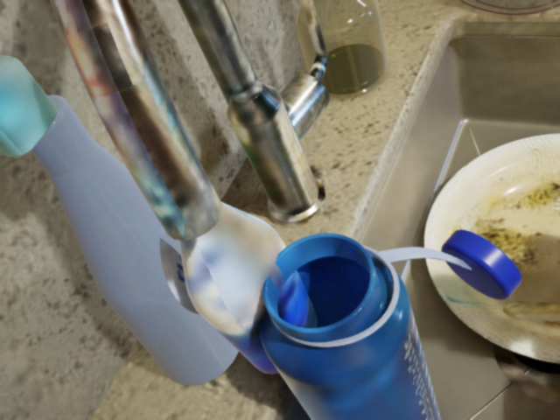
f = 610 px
Q1. Depth of pixel column 239, row 36 from the viewer? Measure in centimeters. A rough figure will do. Reply in plain English.
A1. Somewhere near 43 cm.

Q2. What's the depth of the blue water bottle at pixel column 345, row 351 in this frame? Measure in centimeters. A rough figure will do. Reply in plain English.
A2. That's 35 cm.

Q3. Is pixel column 432, row 30 more than 90 cm from where the picture was taken?
A3. Nope

Q4. Please give distance of the blue water bottle at pixel column 345, row 351 from pixel column 50, row 379. Measure in centimeters. A rough figure will do. Reply in plain English.
A4. approx 22 cm

Q5. Tell me how far into the scene pixel column 329, row 136 sits, measured from the camera. Measure in centimeters. A rough figure will do. Reply in plain English.
A5. Approximately 59 cm.

Q6. What's the distance to pixel column 305, row 356 from the camera position? Measure in centimeters. A rough figure will do. Reply in plain English.
A6. Estimated at 35 cm.

Q7. Could you check if pixel column 10, row 359 is closer to the camera than 59 cm?
A7. Yep

